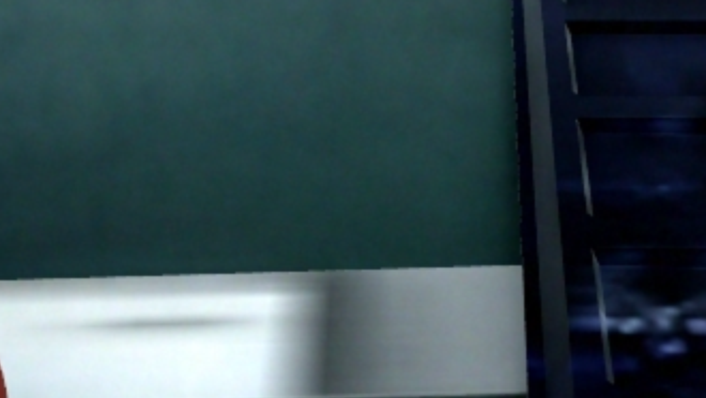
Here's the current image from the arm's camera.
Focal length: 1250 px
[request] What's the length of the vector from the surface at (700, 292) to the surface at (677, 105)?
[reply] 8.0 cm
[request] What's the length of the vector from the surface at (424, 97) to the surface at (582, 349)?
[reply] 14.5 cm
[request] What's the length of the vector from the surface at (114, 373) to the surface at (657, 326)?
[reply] 12.6 cm
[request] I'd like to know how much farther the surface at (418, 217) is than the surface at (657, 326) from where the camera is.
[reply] 6.1 cm
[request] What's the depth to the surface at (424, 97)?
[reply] 39.8 cm
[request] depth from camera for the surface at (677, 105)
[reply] 35.4 cm
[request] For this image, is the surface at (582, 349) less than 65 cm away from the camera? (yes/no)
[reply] yes
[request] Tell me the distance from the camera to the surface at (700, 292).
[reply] 29.1 cm
